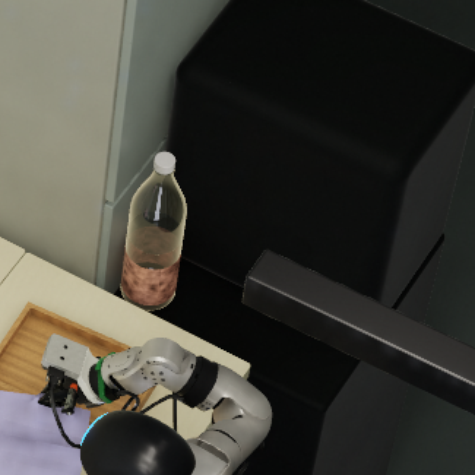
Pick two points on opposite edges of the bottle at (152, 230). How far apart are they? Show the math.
True span ≈ 8.5 cm
Edge pixels: (127, 227), (183, 235)
Apparent span = √((183 − 127)² + (235 − 227)²) = 57 px
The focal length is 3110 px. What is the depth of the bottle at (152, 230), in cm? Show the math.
Depth = focal length × true span ÷ apparent span = 3110 × 8.5 ÷ 57 = 463.8 cm
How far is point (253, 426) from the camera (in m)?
4.254
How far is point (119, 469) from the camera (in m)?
3.895
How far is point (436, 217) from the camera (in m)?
4.706
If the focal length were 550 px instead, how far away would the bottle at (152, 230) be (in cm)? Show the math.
Depth = focal length × true span ÷ apparent span = 550 × 8.5 ÷ 57 = 82.0 cm
